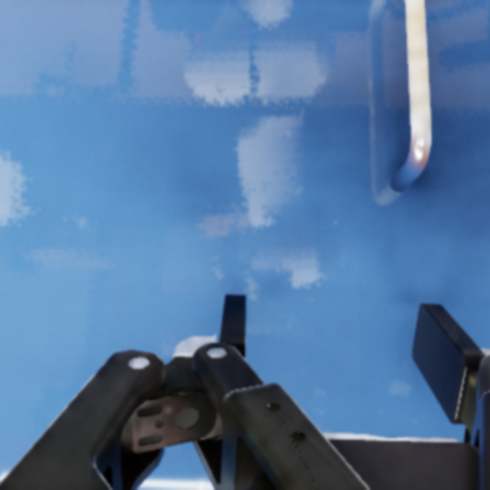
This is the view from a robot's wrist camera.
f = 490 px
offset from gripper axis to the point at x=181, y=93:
56mm left and 76mm up
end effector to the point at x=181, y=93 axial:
59mm
